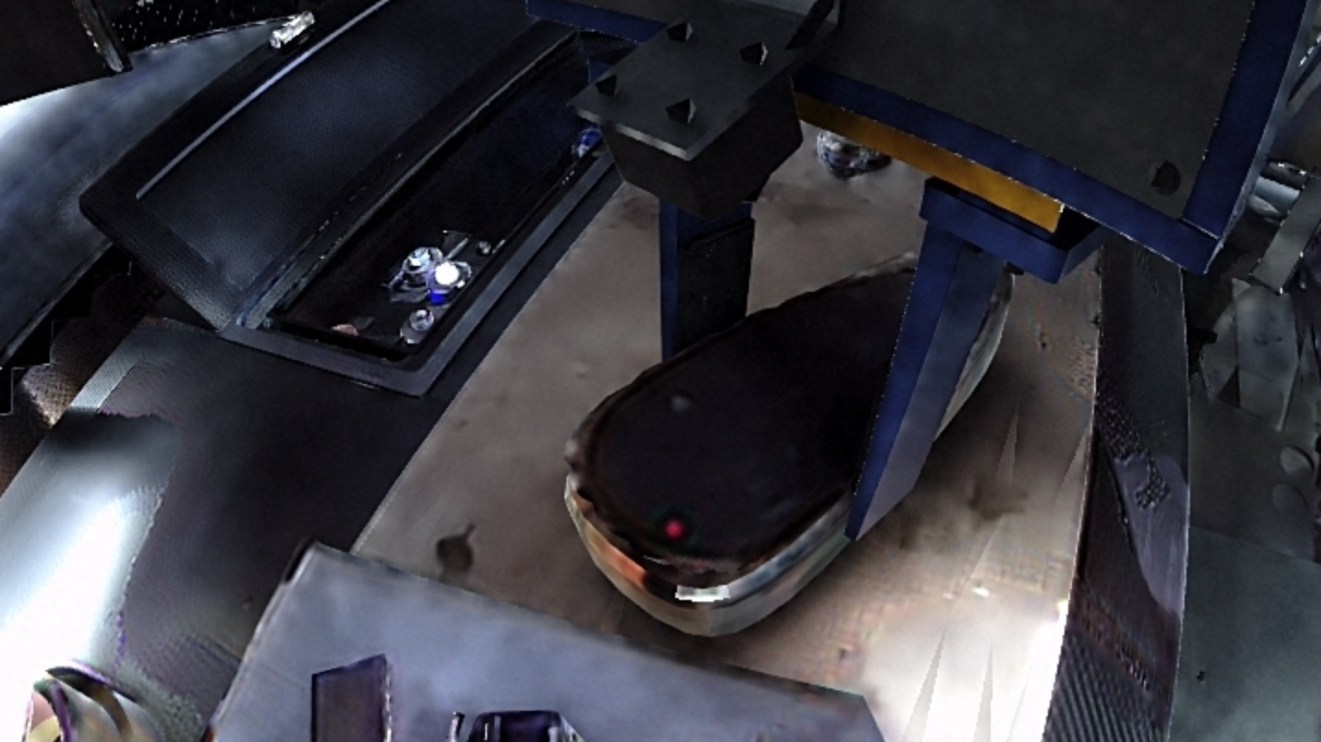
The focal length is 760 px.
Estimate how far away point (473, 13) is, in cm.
45.7
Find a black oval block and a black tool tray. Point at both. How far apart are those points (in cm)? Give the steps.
Black oval block: at (718, 532), depth ~ 16.3 cm
Black tool tray: at (493, 172), depth ~ 47.6 cm
Difference in the image plane ~ 25.2 cm
Depth difference = 47.6 - 16.3 = 31.3 cm
Straight-line distance = sqrt(difference in the image plane**2 + depth difference**2) = sqrt(25.2**2 + 31.3**2) = 40.2 cm
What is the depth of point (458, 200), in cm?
45.2
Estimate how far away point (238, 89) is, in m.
0.344
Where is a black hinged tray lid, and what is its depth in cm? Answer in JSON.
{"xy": [209, 185], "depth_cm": 33.4}
